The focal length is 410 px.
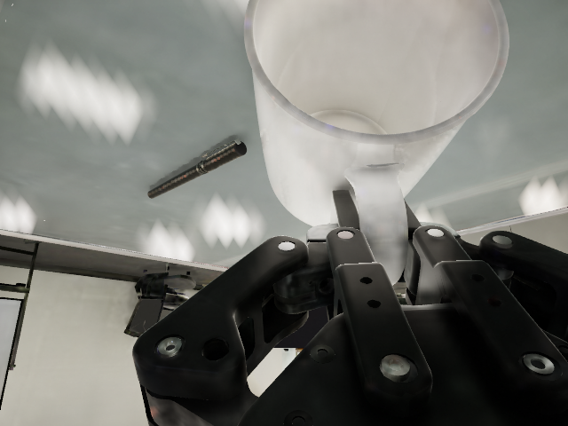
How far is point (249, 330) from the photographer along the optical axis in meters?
0.11

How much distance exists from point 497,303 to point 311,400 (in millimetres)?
47

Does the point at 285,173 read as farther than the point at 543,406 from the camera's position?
Yes

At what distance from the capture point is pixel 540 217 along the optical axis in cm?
46.8

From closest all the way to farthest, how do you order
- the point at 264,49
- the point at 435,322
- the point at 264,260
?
the point at 435,322
the point at 264,260
the point at 264,49

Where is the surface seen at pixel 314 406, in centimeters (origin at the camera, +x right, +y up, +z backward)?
(0.6, -3.5, -7.4)

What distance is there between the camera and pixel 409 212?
146mm

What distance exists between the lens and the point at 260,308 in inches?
4.26

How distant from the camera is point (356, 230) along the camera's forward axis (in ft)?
0.42

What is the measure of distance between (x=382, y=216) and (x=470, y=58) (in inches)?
2.95

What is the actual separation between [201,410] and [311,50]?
171mm

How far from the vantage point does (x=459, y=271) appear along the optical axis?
100 millimetres

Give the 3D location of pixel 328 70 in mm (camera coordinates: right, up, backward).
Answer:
(24, 77, -220)

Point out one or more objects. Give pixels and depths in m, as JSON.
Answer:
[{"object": "dark pen", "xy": [174, 181], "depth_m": 0.349}]

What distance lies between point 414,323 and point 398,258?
0.04 meters

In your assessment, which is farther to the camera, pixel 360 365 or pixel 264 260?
pixel 264 260

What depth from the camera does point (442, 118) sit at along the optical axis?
18.1 centimetres

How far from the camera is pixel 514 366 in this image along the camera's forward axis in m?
0.07
